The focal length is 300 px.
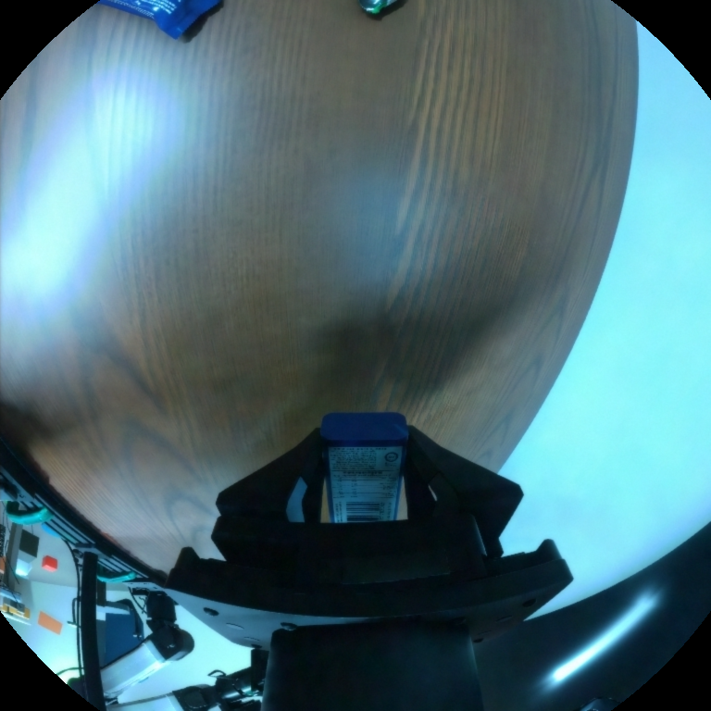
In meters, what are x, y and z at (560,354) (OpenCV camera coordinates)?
(0.311, -0.002, 0.384)

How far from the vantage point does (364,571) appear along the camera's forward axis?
0.055m

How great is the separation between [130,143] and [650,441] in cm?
67.1

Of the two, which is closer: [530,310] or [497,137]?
[497,137]

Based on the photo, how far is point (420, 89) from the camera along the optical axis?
5.28 inches

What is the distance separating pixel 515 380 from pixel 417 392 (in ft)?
0.548

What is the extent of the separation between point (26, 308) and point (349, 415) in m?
0.229

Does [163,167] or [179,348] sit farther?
[179,348]

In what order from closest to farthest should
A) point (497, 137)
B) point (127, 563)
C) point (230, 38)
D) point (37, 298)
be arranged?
point (230, 38) → point (37, 298) → point (497, 137) → point (127, 563)

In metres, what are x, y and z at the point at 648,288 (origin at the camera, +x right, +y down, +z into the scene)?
(0.439, -0.100, 0.291)

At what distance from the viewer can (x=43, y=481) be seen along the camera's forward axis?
185 mm

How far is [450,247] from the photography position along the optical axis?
0.697ft

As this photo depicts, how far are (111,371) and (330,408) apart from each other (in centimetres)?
18.6

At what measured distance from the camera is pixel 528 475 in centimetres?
57.4

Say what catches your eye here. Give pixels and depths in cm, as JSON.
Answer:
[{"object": "mint box", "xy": [378, 472], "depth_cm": 13.4}]

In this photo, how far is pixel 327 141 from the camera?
0.141 metres

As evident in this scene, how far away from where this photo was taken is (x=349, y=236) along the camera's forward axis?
18.2cm

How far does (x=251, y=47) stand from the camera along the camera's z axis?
0.303ft
